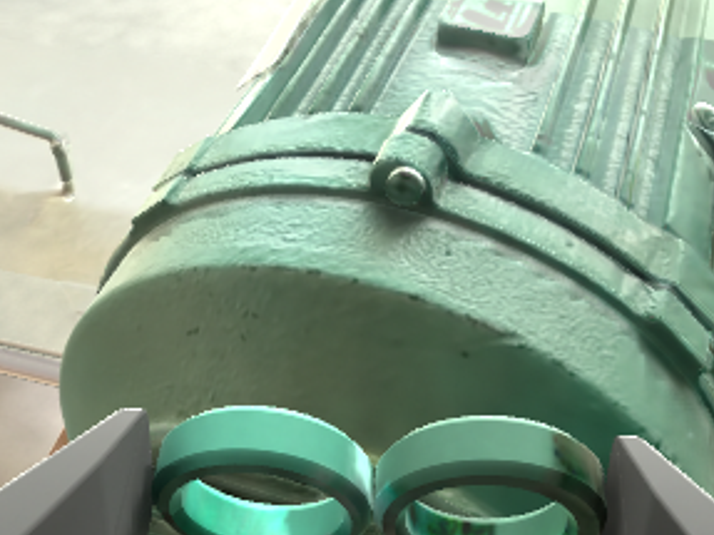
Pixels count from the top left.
> Report the depth value at the point at (250, 456). Answer in centimeters. A rough figure will do. Say it as you would aloud.
eleven centimetres
> Report the depth value at the point at (454, 51). Answer in centimeters. A rough figure will do. Say it as you would aloud.
twenty-eight centimetres
> Report the depth value at the point at (354, 123). Answer in centimeters. A rough figure will do. Say it as you would aloud.
twenty-five centimetres
> Report the depth value at the point at (230, 172). Answer in centimeters. A rough figure will do. Say it as you would aloud.
twenty-five centimetres
> Report the depth value at the point at (255, 143). Answer in centimeters. A rough figure will do. Say it as you would aloud.
twenty-six centimetres
> Report the depth value at the point at (125, 312). Answer in centimeters. A rough figure will do. Say it as you would aloud.
twenty-five centimetres
